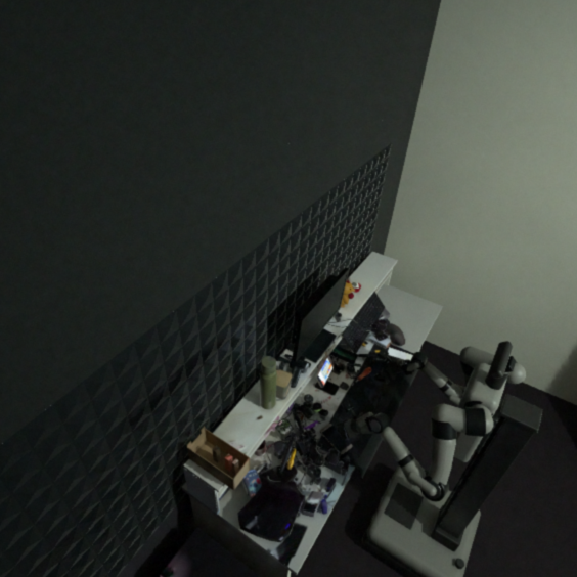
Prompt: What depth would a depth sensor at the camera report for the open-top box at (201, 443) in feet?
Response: 5.5 ft

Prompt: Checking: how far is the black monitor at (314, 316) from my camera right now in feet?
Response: 6.3 ft

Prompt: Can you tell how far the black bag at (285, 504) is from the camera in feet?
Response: 5.6 ft

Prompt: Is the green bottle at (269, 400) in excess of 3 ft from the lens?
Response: yes

